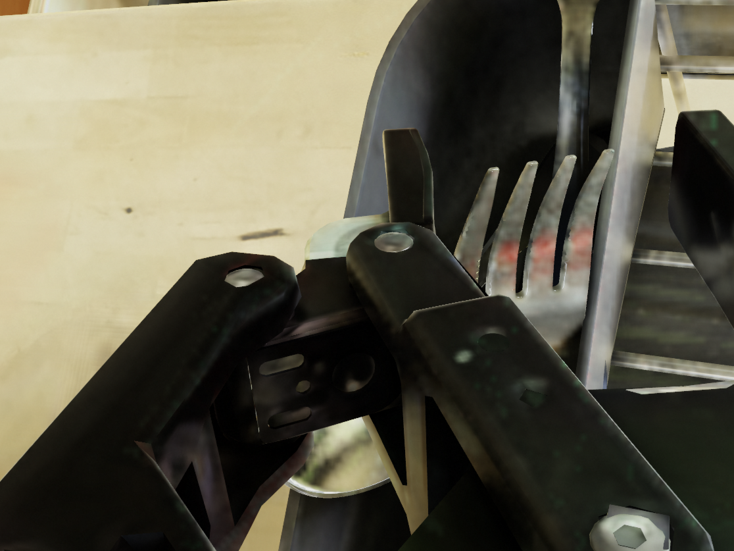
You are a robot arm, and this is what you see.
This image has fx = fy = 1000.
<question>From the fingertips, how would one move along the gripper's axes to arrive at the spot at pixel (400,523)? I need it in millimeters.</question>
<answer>Left: 24 mm / down: 99 mm / forward: 18 mm.</answer>
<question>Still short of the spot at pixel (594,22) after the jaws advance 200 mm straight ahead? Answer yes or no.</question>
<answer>No.</answer>
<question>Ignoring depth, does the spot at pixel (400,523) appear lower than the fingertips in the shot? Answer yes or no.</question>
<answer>Yes.</answer>
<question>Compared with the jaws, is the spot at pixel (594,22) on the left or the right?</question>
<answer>Right.</answer>
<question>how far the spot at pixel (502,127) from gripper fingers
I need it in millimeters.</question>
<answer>92 mm.</answer>
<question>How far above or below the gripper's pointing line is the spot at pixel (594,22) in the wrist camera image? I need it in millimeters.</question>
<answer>Up: 2 mm.</answer>
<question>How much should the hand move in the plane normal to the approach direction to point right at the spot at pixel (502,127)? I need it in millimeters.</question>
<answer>Right: 6 mm / down: 29 mm.</answer>
